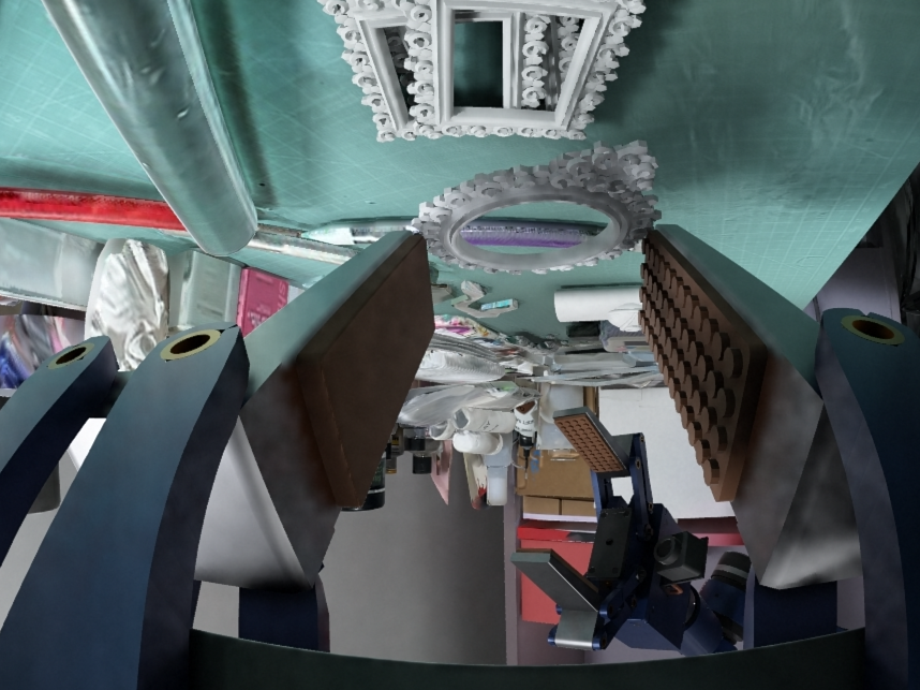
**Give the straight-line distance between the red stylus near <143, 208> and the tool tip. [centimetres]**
Looks like 12.1 cm.

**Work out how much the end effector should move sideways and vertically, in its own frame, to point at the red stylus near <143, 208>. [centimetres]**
It's 11.6 cm to the left and 2.0 cm up.

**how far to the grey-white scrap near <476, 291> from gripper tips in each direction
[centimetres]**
2.9 cm to the left, 5.2 cm down and 14.5 cm forward.

